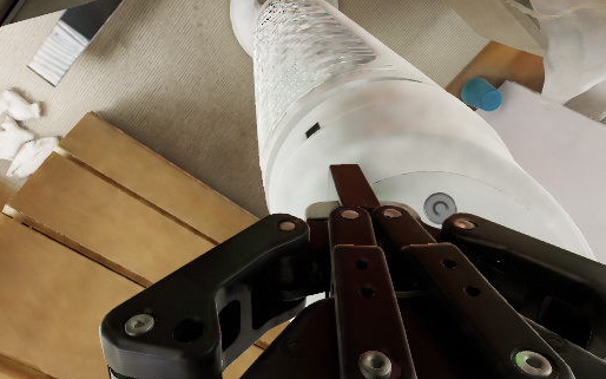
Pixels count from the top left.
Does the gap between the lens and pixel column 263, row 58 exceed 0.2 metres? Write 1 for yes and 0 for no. 1
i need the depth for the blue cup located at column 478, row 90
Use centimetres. From where the picture was taken, the blue cup located at column 478, row 90 is about 109.8 centimetres away.
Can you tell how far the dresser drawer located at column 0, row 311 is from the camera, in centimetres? From the lens, the dresser drawer located at column 0, row 311 is about 51.4 centimetres away.
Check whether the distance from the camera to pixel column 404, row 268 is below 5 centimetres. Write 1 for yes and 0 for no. 0
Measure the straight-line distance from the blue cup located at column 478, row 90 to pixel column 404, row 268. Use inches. A string stretched from the blue cup located at column 478, row 90 to pixel column 404, row 268 would measure 43.5 inches.
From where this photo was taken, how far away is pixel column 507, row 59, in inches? From the lens, pixel column 507, row 59 is about 44.7 inches away.
